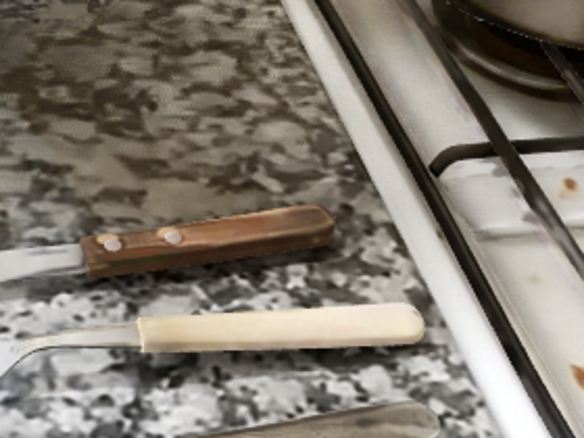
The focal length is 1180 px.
Which of point (x=322, y=430) and point (x=315, y=53) is the camera farther from? point (x=315, y=53)
How far are the small wooden handled knife at (x=42, y=263) and point (x=582, y=288) from each other? approximately 0.221 m
Work out whether point (x=582, y=288) or point (x=209, y=332) is the more distant one. point (x=582, y=288)
Which is nearest the camera out of point (x=224, y=236) and point (x=315, y=42)? point (x=224, y=236)
Is distance camera to the small wooden handled knife at (x=42, y=263) smaller than 0.2 m? Answer yes or no. no
